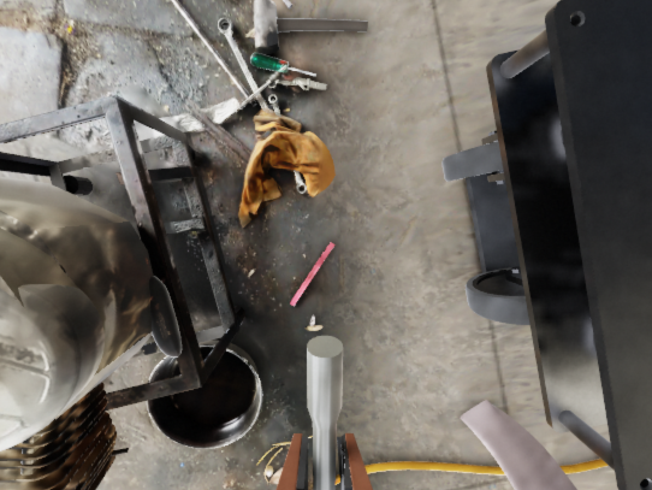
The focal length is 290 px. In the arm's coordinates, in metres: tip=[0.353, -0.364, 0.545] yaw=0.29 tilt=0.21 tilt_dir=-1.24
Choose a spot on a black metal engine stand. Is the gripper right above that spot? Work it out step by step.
Black metal engine stand: at (141, 194)
Going straight down, the gripper lands at: (319, 265)
Error right in the picture ≈ -0.238 m
Error up in the picture ≈ 0.141 m
Picture right, in the arm's axes = (cos(yaw), sin(yaw)) = (cos(0.29), sin(0.29)) = (0.958, 0.286)
Picture up, in the arm's axes = (-sin(yaw), cos(yaw)) = (-0.286, 0.958)
Move = error right * picture right + error up * picture up = -0.238 * (0.958, 0.286) + 0.141 * (-0.286, 0.958) = (-0.268, 0.067) m
New position = tip + move = (0.353, -0.364) + (-0.268, 0.067) = (0.085, -0.297) m
Length of the move = sqrt((-0.268)^2 + 0.067^2) = 0.276 m
Lined up (within 0.02 m)? 0.276 >= 0.02, so no
